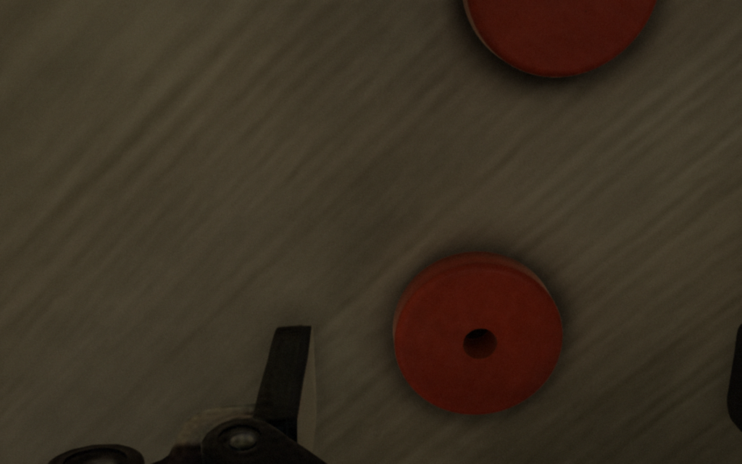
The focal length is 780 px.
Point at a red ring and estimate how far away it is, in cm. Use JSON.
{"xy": [512, 346], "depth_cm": 17.0}
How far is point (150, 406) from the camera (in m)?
0.184
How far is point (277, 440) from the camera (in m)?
0.110
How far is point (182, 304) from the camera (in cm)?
17.5
